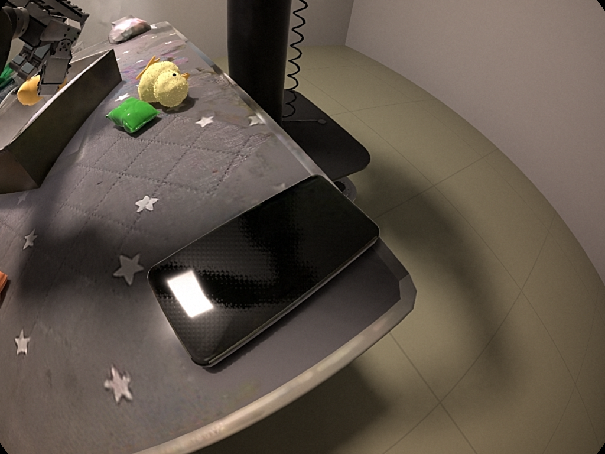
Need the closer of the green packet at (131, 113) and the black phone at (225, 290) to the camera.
The black phone
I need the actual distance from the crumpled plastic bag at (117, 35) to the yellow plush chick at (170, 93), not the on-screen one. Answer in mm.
643 millimeters
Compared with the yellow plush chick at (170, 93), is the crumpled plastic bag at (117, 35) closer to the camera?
No
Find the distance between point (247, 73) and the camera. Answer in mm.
545 millimeters
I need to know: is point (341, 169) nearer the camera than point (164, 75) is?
No
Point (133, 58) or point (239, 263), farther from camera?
Point (133, 58)
